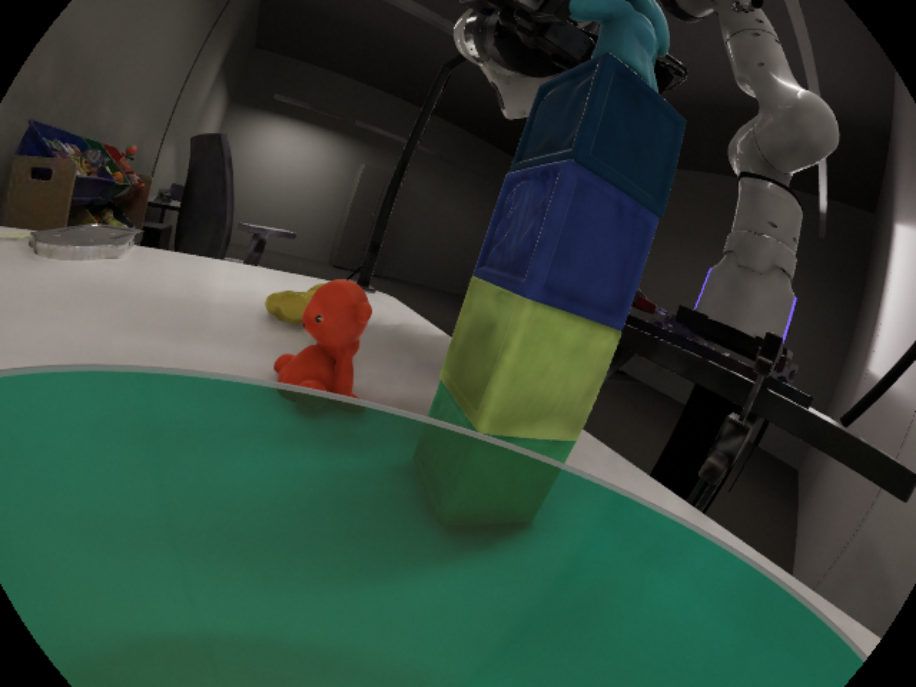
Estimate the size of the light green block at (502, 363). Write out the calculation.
True span ≈ 7.3 cm
Edges: (449, 344), (596, 399)
Apparent span = √((596 - 449)² + (399 - 344)²) = 157 px
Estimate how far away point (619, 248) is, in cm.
13.0
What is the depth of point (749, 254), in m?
0.353
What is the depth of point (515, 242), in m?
0.139
